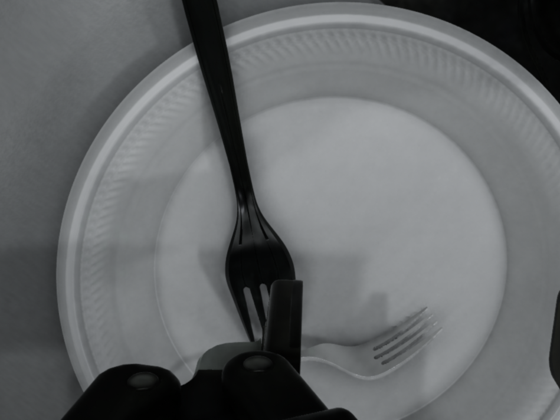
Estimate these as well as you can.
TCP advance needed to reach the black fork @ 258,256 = 10.9 cm
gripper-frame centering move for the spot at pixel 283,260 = left 3.9 cm / down 3.1 cm
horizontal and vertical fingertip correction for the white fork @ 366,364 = left 0.4 cm / down 8.1 cm
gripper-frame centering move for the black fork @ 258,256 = left 4.9 cm / down 2.9 cm
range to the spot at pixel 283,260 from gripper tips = 12.0 cm
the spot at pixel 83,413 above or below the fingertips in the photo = below
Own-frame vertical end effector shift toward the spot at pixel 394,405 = down
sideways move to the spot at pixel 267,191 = left 4.7 cm
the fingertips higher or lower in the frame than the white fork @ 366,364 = higher
